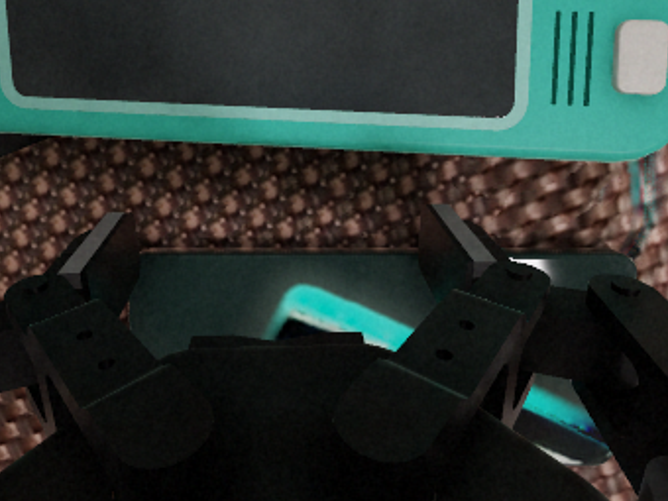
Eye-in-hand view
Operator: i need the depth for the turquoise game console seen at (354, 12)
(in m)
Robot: 0.115 m
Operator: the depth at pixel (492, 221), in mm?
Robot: 167 mm
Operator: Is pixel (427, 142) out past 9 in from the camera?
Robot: no
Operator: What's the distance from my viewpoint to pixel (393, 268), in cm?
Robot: 16.0 cm
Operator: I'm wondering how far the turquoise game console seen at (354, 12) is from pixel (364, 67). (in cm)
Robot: 1.4 cm
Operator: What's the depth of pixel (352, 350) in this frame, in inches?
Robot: 3.5 in
